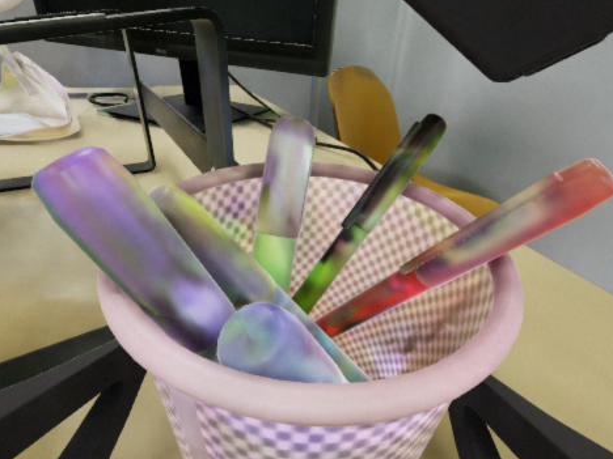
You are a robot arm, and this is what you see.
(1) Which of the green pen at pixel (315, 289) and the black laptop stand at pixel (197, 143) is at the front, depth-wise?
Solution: The green pen is the nearer one.
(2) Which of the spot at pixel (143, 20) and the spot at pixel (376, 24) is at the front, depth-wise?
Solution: The spot at pixel (143, 20) is the nearer one.
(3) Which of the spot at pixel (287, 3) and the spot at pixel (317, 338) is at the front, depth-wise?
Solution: The spot at pixel (317, 338) is the nearer one.
